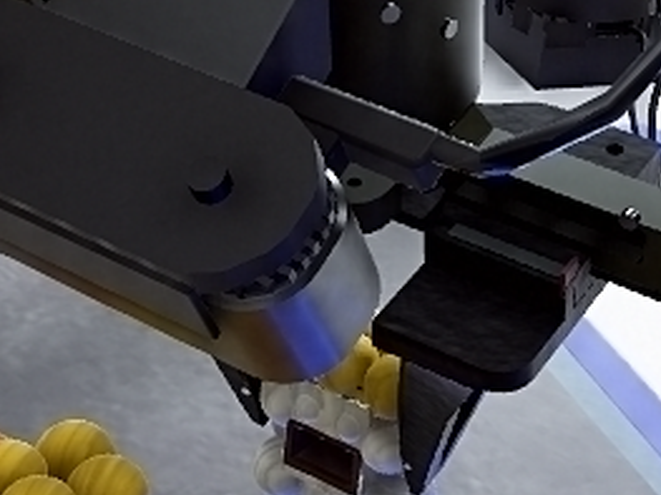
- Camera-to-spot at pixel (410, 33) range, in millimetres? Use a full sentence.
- The spot at pixel (410, 33) sits 299 mm from the camera.
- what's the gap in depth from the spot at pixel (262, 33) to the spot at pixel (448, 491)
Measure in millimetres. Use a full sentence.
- How much farther the spot at pixel (448, 491) is than the spot at pixel (262, 33) from the camera: 182 mm.
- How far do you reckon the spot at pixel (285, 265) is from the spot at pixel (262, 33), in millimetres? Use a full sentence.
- The straight-line distance between the spot at pixel (285, 265) and the spot at pixel (262, 33) is 39 mm.
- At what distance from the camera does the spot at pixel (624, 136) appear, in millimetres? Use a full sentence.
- The estimated depth of the spot at pixel (624, 136) from the camera is 331 mm.
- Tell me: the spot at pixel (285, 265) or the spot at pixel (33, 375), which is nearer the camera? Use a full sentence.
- Depth-wise, of the spot at pixel (285, 265) and the spot at pixel (33, 375), the nearer is the spot at pixel (285, 265).
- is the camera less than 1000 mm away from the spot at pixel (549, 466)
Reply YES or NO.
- YES
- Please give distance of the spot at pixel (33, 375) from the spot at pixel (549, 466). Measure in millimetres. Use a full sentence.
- The distance separating the spot at pixel (33, 375) and the spot at pixel (549, 466) is roughly 131 mm.
